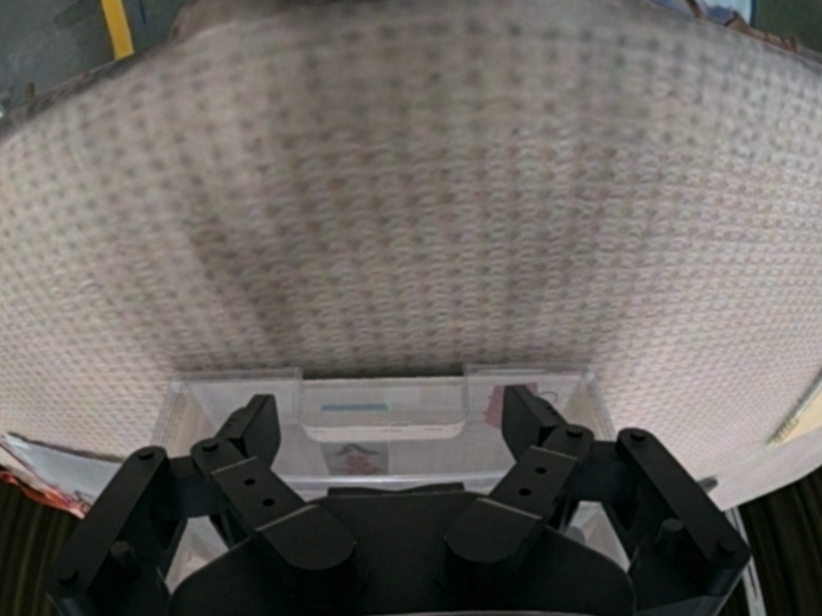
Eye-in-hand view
1. The orange lanyard at column 81, row 496, relative to the gripper: left side or right side?
left
2. The point at column 18, row 414, relative to the gripper: left side or right side?
left
3. The point at column 122, row 459, relative to the gripper: left side or right side?
left
4. The point at column 696, row 399, relative to the gripper: left side or right side?
right
5. What vertical correction in the tool frame aligns the tool tip with the orange lanyard at column 81, row 496, in inches?
7.0 down
6. What is the up/down distance the TCP must travel in the tool frame to align with the point at column 696, row 399, in inches?
1.3 down
